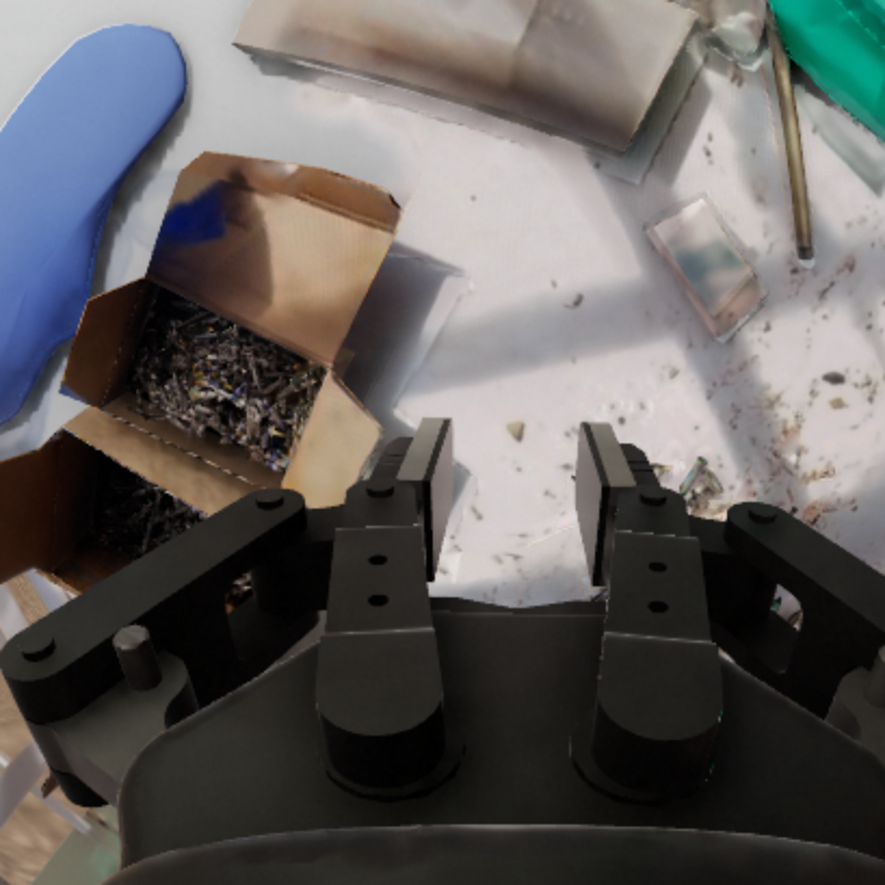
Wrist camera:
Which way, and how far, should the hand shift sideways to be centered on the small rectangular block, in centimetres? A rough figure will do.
right by 7 centimeters
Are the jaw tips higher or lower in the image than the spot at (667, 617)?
higher
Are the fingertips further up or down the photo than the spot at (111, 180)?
down
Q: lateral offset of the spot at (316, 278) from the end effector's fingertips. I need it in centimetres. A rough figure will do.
left by 7 centimeters
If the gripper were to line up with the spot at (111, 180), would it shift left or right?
left
